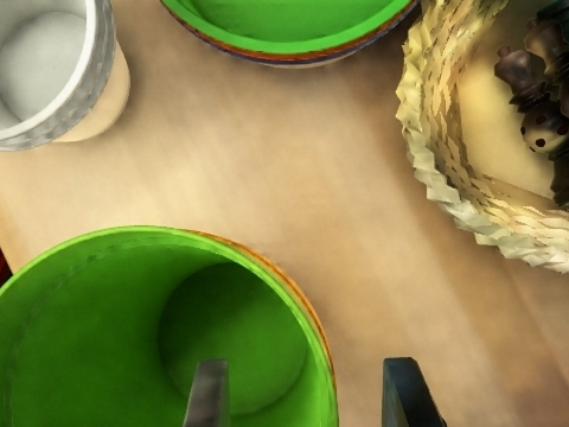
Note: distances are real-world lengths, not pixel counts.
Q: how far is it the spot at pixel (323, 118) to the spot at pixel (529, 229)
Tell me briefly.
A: Around 103 millimetres.
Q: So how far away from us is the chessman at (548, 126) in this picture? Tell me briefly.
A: 309 millimetres.
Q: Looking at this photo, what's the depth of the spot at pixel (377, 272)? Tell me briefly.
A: About 336 millimetres.
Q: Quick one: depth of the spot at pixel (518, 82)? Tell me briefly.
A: I'd say 318 millimetres.
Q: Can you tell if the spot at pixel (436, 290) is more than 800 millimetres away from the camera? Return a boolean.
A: False
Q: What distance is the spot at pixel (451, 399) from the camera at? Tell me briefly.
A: Around 332 millimetres.
